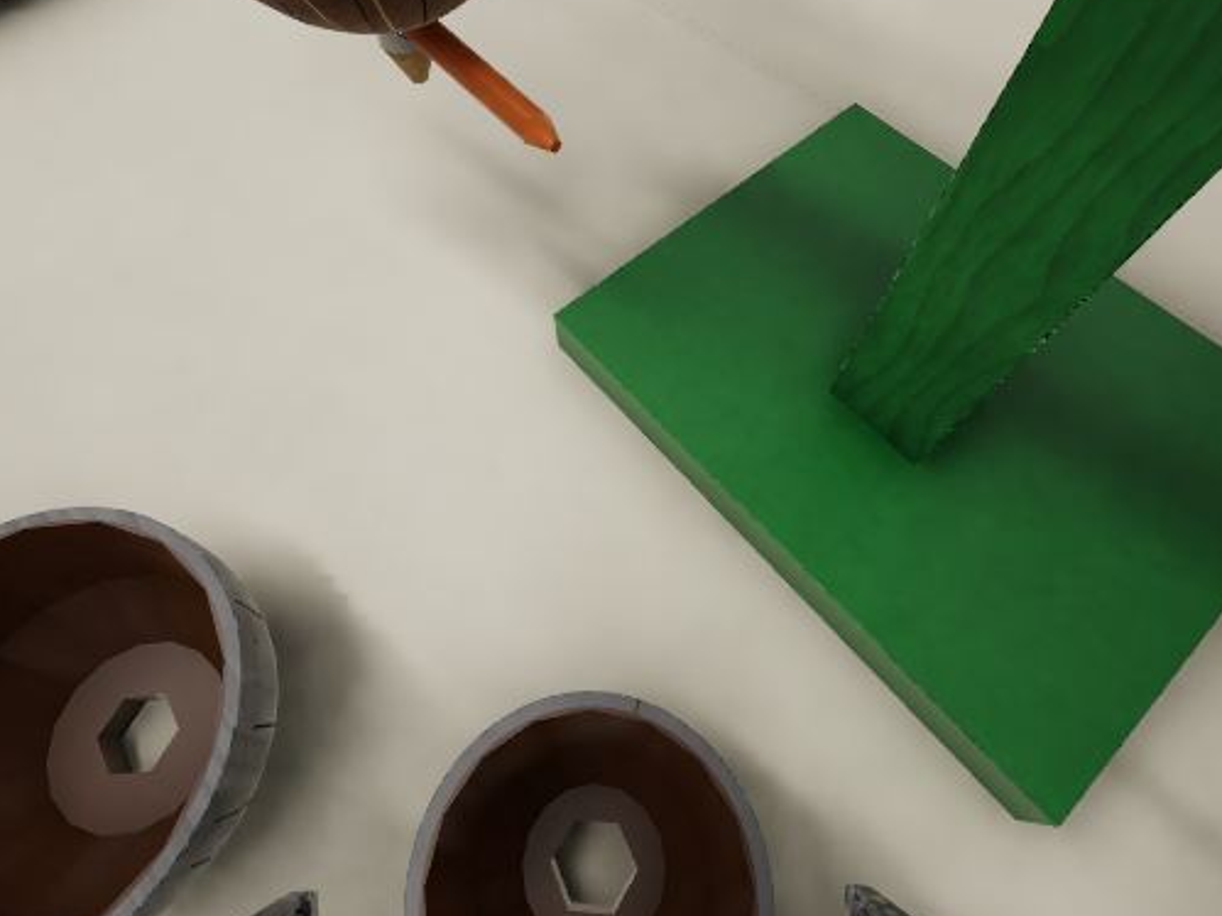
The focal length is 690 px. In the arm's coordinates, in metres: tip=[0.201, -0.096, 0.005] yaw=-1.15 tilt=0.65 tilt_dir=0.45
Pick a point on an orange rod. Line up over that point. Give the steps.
Orange rod: at (515, 113)
Spot straight below the gripper: (591, 870)
Gap right in the picture ≈ -0.013 m
Gap up in the picture ≈ 0.128 m
Picture right, in the arm's axes = (cos(yaw), sin(yaw)) = (cos(-1.15), sin(-1.15)) = (0.408, -0.913)
Picture up, in the arm's axes = (-sin(yaw), cos(yaw)) = (0.913, 0.408)
Move = gap right × picture right + gap up × picture up = -0.013 × (0.408, -0.913) + 0.128 × (0.913, 0.408) = (0.112, 0.064) m
New position = tip + move = (0.201, -0.096) + (0.112, 0.064) = (0.313, -0.032) m
Distance to move = √(0.112² + 0.064²) = 0.129 m
Lined up before the move (within 0.02 m)? 0.129 ≥ 0.02, so no
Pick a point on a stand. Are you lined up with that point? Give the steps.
Stand: at (978, 530)
Spot straight below the gripper: (591, 870)
Gap right in the picture ≈ 0.086 m
Gap up in the picture ≈ 0.065 m
Picture right, in the arm's axes = (cos(yaw), sin(yaw)) = (cos(-1.15), sin(-1.15)) = (0.408, -0.913)
Picture up, in the arm's axes = (-sin(yaw), cos(yaw)) = (0.913, 0.408)
Move = gap right × picture right + gap up × picture up = 0.086 × (0.408, -0.913) + 0.065 × (0.913, 0.408) = (0.094, -0.052) m
New position = tip + move = (0.201, -0.096) + (0.094, -0.052) = (0.295, -0.148) m
Distance to move = √(0.094² + (-0.052)²) = 0.107 m
Lined up (within 0.02 m)? 0.107 ≥ 0.02, so no
